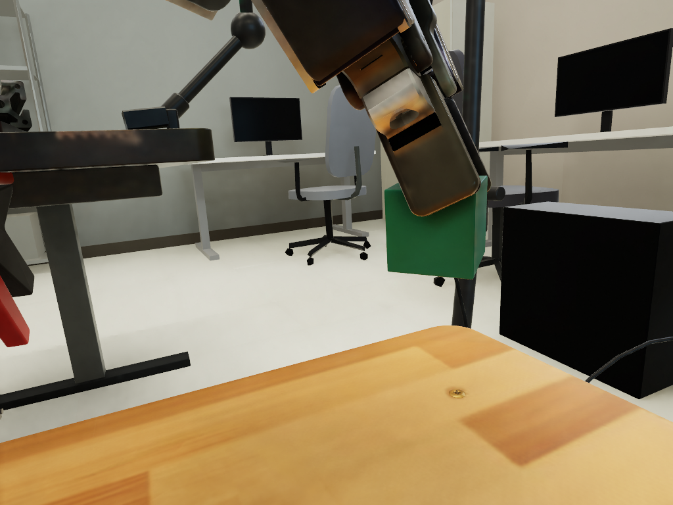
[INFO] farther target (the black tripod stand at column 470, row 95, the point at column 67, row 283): The point at column 67, row 283.
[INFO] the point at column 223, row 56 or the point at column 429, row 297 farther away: The point at column 429, row 297.
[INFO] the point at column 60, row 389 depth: 51.1 in.
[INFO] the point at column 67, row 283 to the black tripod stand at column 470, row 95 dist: 50.9 in.
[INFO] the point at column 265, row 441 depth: 6.1 in.
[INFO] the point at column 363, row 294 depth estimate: 83.0 in.
